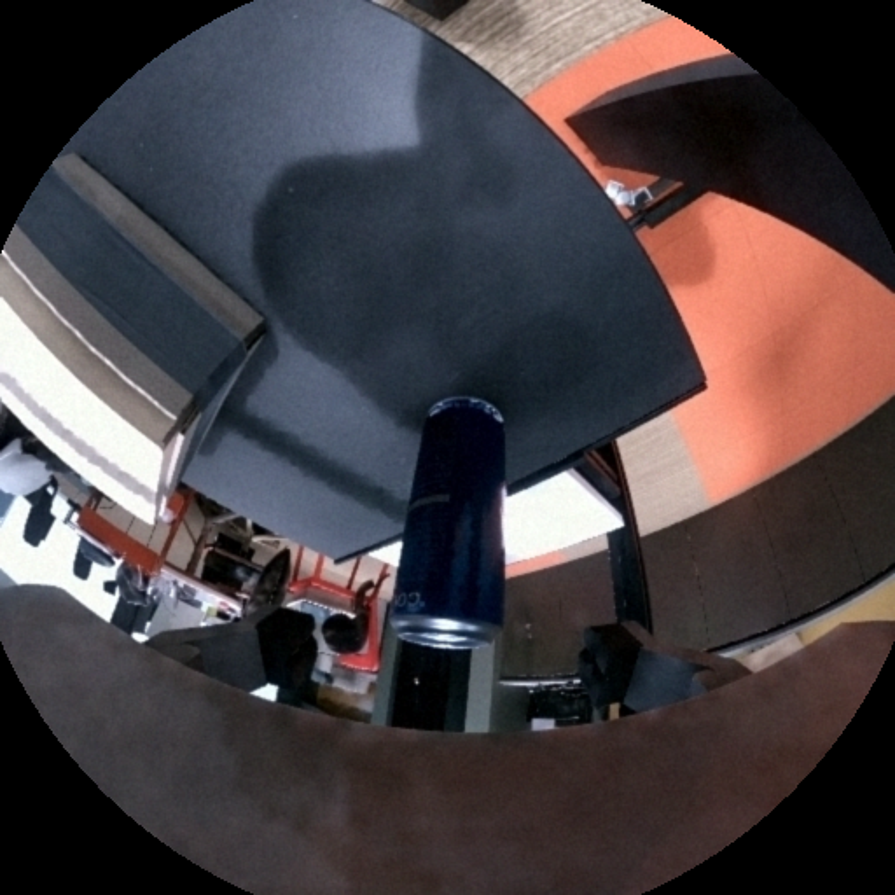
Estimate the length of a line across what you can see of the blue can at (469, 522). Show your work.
Real size ≈ 4.9 cm
Edges: (405, 521), (506, 523)
Apparent size = √((506 - 405)² + (523 - 521)²) = 101 px
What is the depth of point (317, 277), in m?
0.147
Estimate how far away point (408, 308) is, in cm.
15.9
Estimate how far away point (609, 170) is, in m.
0.521
